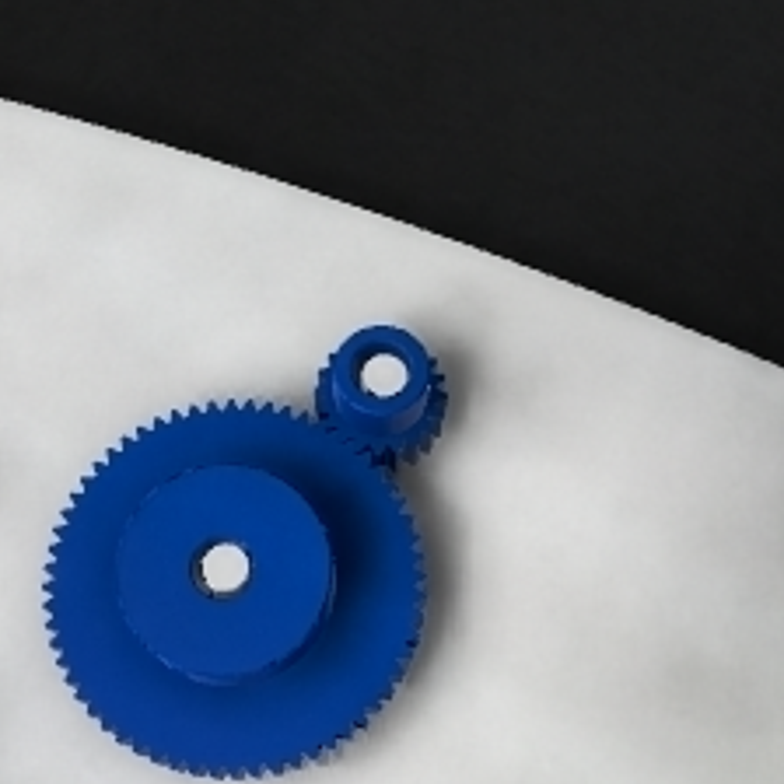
To fit around the large blue disc at 187,491, the fingers should spread 6.2 cm.
From the viewpoint of this photo, the small blue gear is 17.0 cm away.
The actual distance between the small blue gear at 383,418 and the large blue disc at 187,491 is close to 3.3 cm.
